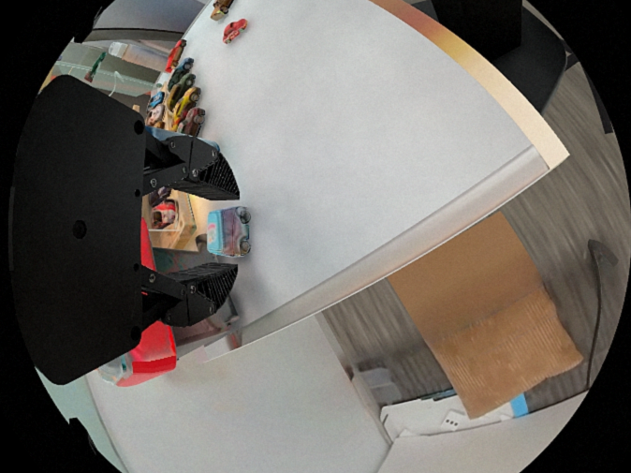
From the lens, the light blue toy car @ [220, 228] is about 19 centimetres away.
In the real scene, the light blue toy car @ [220, 228] and the brown toy car @ [221, 8] are separated by 35 centimetres, point to point.
The dark red toy car @ [184, 127] appears at a camera distance of 26 centimetres.
